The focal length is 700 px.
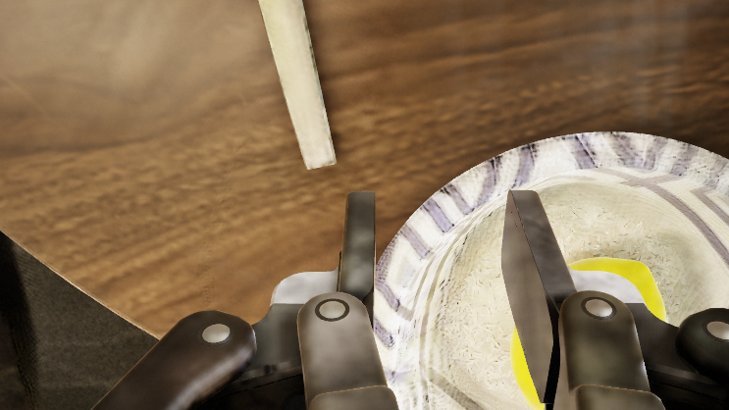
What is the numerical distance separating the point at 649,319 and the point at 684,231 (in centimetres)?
13.9

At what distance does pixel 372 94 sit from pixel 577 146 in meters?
0.071

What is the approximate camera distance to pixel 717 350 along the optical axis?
4.21 inches

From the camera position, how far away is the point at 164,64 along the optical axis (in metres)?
0.234

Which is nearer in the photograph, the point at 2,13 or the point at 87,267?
the point at 2,13

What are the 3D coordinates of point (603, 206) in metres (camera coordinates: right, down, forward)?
(0.084, 0.001, 0.245)

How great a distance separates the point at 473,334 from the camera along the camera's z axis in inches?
10.28

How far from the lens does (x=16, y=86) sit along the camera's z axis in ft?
0.781

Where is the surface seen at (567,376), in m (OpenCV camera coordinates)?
(0.031, 0.026, 0.105)

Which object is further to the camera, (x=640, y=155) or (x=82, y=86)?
(x=82, y=86)

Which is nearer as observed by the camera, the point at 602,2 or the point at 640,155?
the point at 640,155

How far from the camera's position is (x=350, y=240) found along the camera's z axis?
0.449ft

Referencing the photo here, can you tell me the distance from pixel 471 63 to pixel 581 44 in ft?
0.119

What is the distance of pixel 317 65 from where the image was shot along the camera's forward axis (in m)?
0.232

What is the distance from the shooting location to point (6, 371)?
155.4 cm

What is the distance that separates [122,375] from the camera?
5.066 feet

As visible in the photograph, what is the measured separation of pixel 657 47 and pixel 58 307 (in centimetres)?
149.7
